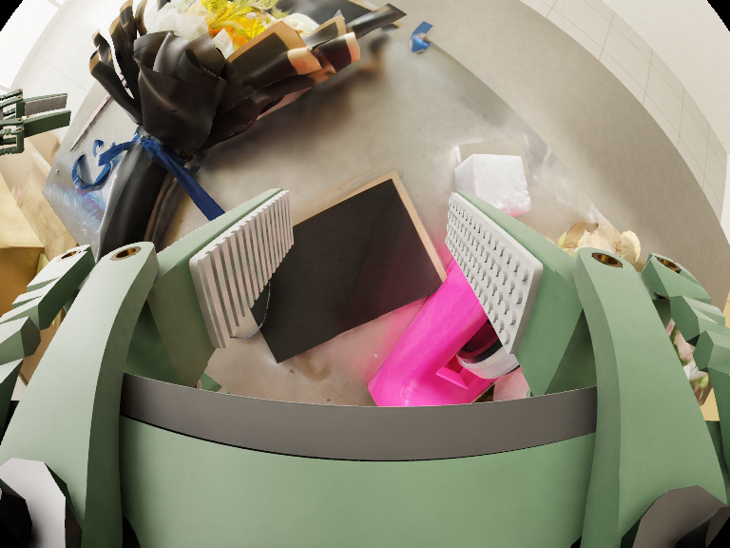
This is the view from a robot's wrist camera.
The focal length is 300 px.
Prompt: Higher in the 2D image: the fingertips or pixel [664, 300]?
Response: The fingertips

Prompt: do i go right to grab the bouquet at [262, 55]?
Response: No

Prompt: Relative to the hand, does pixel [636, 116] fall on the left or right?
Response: Right

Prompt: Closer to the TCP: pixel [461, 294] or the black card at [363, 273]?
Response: Pixel [461, 294]

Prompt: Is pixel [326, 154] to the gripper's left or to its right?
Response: Left

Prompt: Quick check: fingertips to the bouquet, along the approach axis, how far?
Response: 3.4 inches

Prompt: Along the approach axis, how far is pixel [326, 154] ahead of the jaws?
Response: 6.9 inches

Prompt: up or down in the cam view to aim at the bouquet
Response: Up

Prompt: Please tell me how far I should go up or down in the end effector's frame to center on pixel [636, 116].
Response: 4.5 inches up

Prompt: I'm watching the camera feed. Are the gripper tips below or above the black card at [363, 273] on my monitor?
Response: Above

